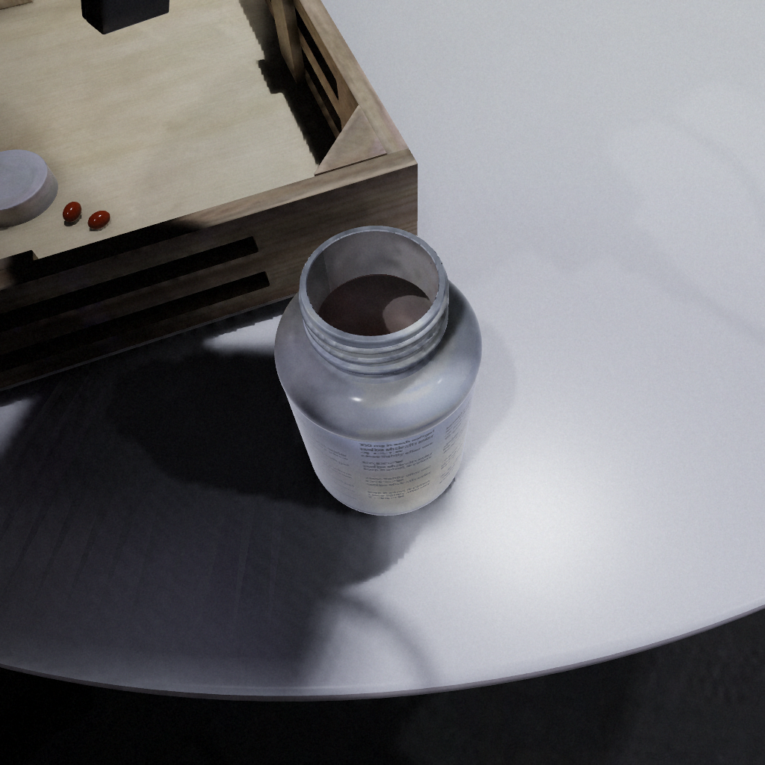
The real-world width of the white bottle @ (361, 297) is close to 5.3cm.
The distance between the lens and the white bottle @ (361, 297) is 19.9cm.
